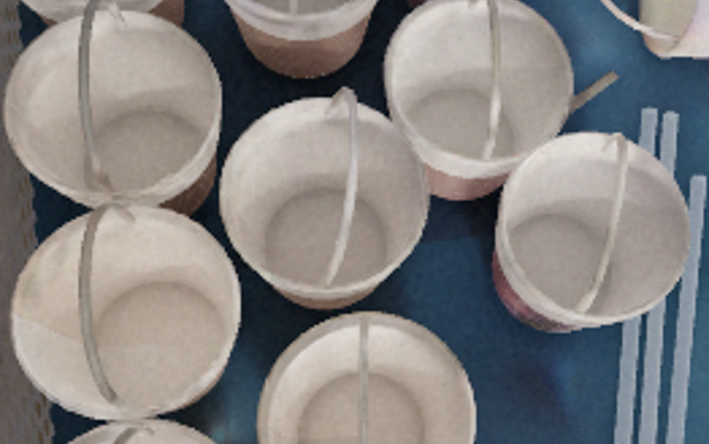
Query: Report the point-to-point distance between the long thin stick at 675,442 and the point at 612,347.
Result: 48 millimetres.
Query: Give the depth of the long thin stick at 675,442 relative to the camera.
Result: 411 millimetres.
Query: Please report the distance between the lens and the point at 288,128.
Result: 386 millimetres.
Query: Find the depth of the point at 531,193.
Result: 412 millimetres.
